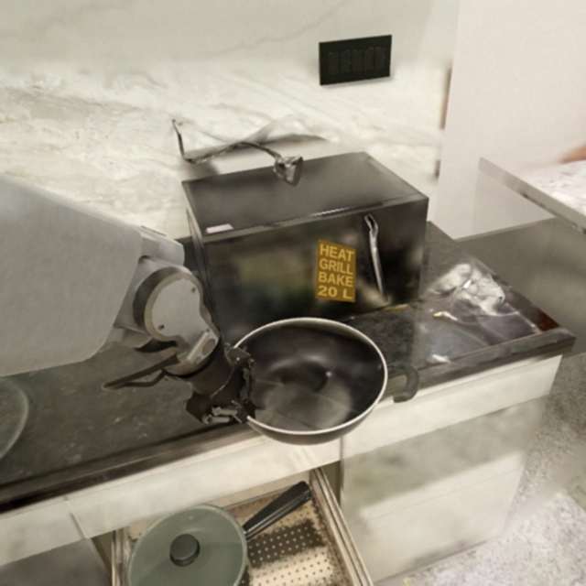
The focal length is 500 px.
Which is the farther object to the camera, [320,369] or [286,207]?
[286,207]

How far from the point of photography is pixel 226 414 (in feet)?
1.866

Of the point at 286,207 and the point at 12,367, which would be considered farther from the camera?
the point at 286,207

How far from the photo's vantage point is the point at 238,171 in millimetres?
1117

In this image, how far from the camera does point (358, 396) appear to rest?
2.370 feet

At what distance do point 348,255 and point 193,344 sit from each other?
1.972ft

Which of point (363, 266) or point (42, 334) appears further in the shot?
point (363, 266)

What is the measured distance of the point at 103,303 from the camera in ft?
1.010

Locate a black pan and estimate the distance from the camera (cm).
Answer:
(342,377), 75.7 cm

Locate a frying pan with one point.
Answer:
[284, 514]

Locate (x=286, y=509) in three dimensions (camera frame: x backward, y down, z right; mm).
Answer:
(-998, 431, -14)

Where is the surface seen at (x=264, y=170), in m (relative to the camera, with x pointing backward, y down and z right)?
(-1.113, -0.271, -0.064)

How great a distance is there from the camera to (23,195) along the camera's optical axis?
21.9cm

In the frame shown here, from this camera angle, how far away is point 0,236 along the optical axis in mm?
208

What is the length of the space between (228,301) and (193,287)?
21.25 inches

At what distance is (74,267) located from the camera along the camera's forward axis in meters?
0.264

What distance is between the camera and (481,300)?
1.063 metres

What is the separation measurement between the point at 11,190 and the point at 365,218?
2.504ft

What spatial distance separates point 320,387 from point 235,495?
1.524 feet
